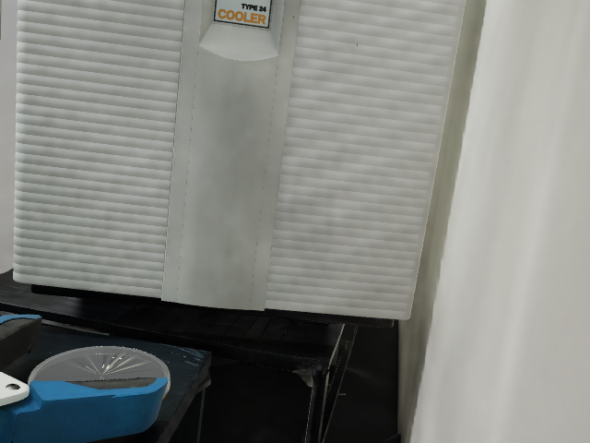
At what distance from the camera does pixel (416, 42) appear?
A) 47 centimetres
B) 97 centimetres
A
So how far away from us is pixel (422, 209) in this picture?
A) 13 centimetres
B) 20 centimetres
C) 50 centimetres
D) 32 centimetres
C
Looking at this photo, what's the depth of pixel (81, 249)?
A) 28 centimetres
B) 49 centimetres
B
Kindly provide the distance between pixel (126, 313) and pixel (189, 230).
A) 8 centimetres
B) 14 centimetres
B
Which one is closer to the lens, pixel (577, 263) or pixel (189, 230), in this image?
A) pixel (189, 230)
B) pixel (577, 263)
B
Check whether the distance from the camera to pixel (266, 188) is below 22 centimetres.
A) Yes
B) No
B
Looking at this photo, what's the depth of pixel (126, 313)?
A) 57 centimetres
B) 88 centimetres
A
